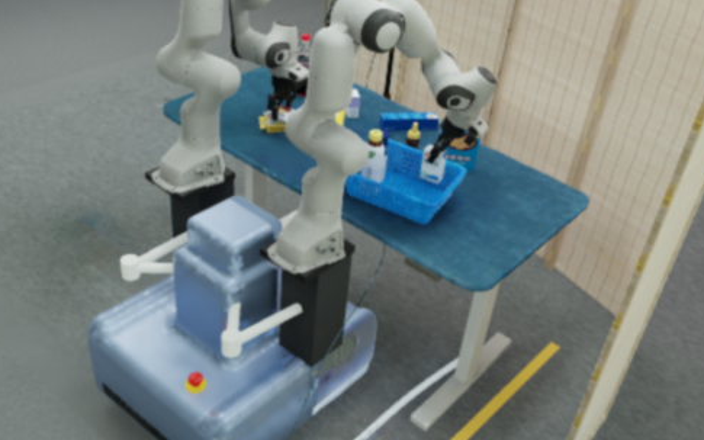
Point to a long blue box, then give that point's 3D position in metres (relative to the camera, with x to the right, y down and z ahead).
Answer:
(396, 122), at (0.163, -0.353, 2.705)

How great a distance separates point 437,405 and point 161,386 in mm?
953

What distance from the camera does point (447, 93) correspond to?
202.8 centimetres

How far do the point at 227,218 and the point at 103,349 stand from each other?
0.580m

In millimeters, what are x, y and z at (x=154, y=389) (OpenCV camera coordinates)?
(-572, 495, 2236)

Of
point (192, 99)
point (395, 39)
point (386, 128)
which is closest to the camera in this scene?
point (395, 39)

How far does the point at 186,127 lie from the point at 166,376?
0.737 metres

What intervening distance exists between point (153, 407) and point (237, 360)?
0.274 meters

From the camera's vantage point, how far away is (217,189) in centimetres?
237.1

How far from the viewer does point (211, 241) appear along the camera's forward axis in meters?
2.147

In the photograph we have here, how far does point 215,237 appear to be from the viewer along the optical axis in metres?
2.140

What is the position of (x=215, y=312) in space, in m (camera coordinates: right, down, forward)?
(-0.394, 0.270, 2.212)

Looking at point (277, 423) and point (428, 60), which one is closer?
point (428, 60)

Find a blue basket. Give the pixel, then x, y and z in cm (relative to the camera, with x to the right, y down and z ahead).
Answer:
(424,211), at (21.7, -2.6, 222.1)

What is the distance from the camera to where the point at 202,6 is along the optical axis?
204.4 centimetres

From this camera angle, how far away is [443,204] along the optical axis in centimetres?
234.7

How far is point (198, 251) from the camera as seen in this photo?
221.6cm

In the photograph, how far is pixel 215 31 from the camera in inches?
82.60

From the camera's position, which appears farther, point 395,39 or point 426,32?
point 426,32
